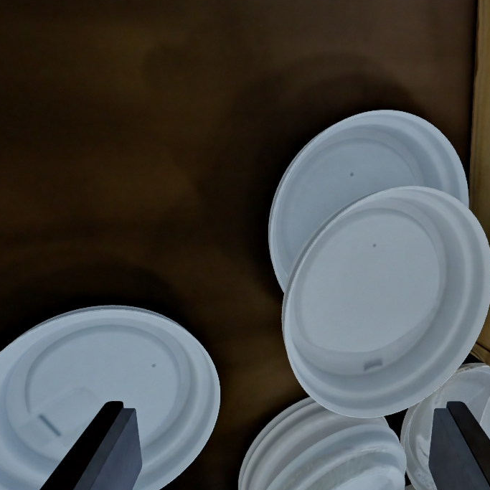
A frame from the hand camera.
Input: How far must the arm move sideways so the gripper is aligned with the white lid at pixel x=407, y=318 (centimetres)?
Output: right by 5.0 centimeters
Input: In the tool frame, what's the up-or-down component of the offset to the spot at x=285, y=455 from the tool axis (centimetres)?
Output: down by 6.8 centimeters
Input: Operator check: the spot at x=389, y=341 left or right of TCP?
Output: right
Input: What's the along-axis gap between the gripper tips and the white lid at pixel x=407, y=318 (centimetres)?
Output: ~7.6 centimeters
